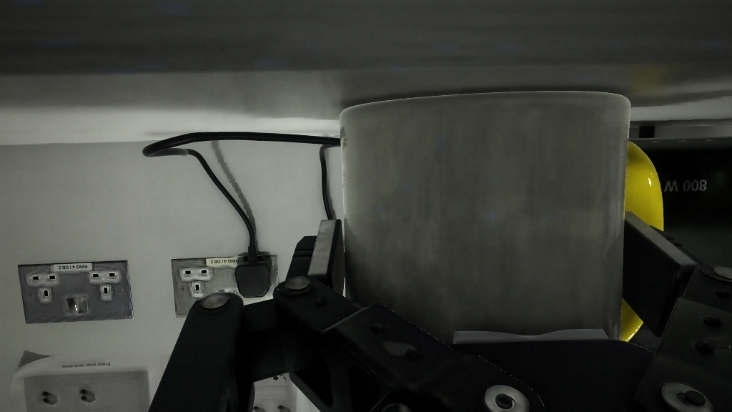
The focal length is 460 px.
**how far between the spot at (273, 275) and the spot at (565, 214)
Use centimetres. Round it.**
58 cm

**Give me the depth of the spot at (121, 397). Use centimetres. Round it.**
66 cm

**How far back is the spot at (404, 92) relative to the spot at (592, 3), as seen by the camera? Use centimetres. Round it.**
4 cm

